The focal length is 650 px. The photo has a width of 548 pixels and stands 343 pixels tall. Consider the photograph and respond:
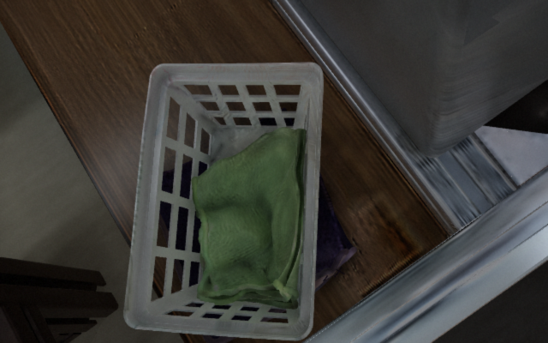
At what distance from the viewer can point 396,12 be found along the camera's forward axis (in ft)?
0.754

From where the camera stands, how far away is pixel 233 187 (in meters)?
0.398

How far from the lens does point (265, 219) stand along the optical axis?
0.392 metres

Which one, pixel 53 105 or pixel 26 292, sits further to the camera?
pixel 53 105

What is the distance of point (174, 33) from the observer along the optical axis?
0.460m

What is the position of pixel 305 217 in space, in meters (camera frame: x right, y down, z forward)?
(0.017, 0.024, 0.347)

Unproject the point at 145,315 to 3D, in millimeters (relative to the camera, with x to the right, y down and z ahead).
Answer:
(-69, 77, 352)

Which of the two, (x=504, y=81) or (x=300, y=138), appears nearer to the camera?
(x=504, y=81)

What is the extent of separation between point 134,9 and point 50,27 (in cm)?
6.6

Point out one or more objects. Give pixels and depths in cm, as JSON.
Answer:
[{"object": "green cloth", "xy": [235, 248], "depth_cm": 38.2}, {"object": "white plastic container", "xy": [307, 75], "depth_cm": 36.3}]

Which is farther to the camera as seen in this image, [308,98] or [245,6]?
[245,6]

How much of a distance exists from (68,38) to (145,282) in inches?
8.44

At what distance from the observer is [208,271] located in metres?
0.390

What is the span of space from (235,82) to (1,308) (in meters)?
0.201

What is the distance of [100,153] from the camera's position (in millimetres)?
452

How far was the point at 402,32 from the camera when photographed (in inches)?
9.40

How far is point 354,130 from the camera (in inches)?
16.47

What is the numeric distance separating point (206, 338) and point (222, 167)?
10.4cm
